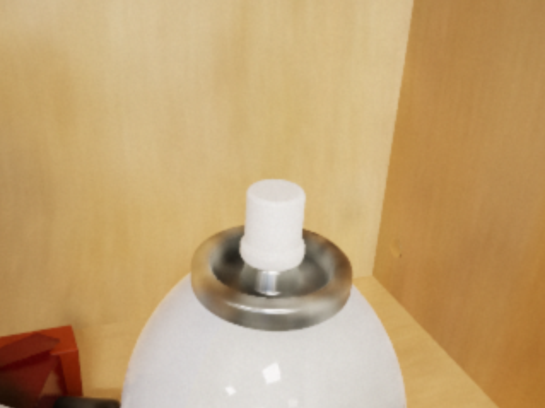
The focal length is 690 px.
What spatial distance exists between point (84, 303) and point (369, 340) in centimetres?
28.4

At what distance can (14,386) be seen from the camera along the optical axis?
0.918 ft

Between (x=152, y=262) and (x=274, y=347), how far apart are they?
0.909 feet

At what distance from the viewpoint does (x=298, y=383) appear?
4.96 inches

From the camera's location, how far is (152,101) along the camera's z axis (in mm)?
351

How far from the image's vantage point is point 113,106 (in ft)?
1.13

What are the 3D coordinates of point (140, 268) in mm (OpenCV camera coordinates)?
(-77, 38, 394)

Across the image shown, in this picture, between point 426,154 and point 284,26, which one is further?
point 426,154

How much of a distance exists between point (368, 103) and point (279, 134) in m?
0.06

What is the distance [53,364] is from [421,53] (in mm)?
250

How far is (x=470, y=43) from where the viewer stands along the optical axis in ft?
1.14

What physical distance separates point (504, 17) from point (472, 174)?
0.256ft

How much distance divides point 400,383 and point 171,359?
4.9 cm

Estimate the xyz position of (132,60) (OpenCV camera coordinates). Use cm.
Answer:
(-7.0, -7.1, 33.7)

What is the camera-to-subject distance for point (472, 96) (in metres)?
0.35

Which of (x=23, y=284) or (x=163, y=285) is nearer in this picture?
(x=23, y=284)

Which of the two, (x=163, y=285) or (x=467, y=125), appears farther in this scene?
(x=163, y=285)

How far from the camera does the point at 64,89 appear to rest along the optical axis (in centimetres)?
33.0

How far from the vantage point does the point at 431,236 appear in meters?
0.40

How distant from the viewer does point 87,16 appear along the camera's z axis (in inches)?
12.58

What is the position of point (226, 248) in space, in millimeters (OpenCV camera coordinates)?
(-10, 10, 146)
